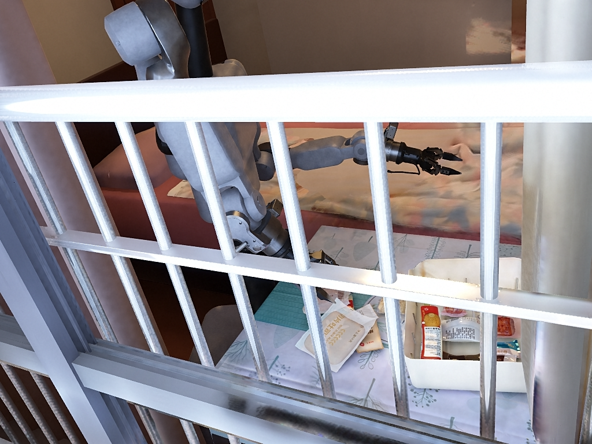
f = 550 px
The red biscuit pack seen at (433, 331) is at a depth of 1.113 meters.
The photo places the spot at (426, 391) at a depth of 1.069 meters.
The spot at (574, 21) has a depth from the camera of 0.547 meters.
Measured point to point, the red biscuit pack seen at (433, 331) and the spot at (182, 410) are 0.532 meters apart.
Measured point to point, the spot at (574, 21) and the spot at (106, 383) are 0.836 meters apart.
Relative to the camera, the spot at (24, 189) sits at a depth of 1.184 meters.
